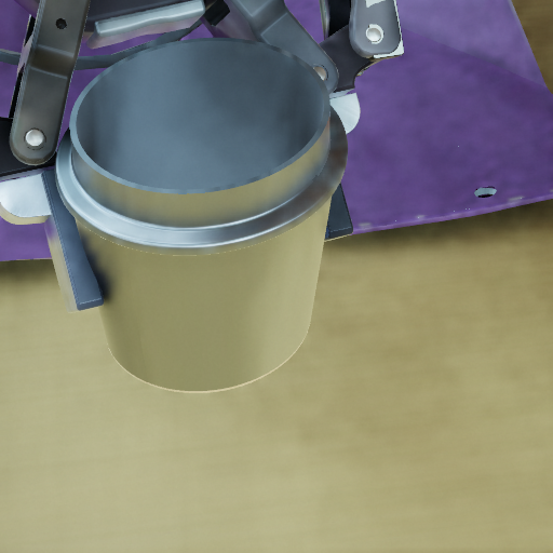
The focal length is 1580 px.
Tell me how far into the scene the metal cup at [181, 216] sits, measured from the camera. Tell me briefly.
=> Close to 14.5 inches.
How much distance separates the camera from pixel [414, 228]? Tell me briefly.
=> It's about 21.9 inches away.
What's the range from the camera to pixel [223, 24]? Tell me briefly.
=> I'd say 16.8 inches.
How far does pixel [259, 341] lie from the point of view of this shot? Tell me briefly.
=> Depth: 16.0 inches.
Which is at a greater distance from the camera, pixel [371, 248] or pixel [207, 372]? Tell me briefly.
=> Pixel [371, 248] is the more distant one.
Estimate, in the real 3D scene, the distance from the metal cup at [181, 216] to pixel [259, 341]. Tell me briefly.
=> That's roughly 2.0 inches.
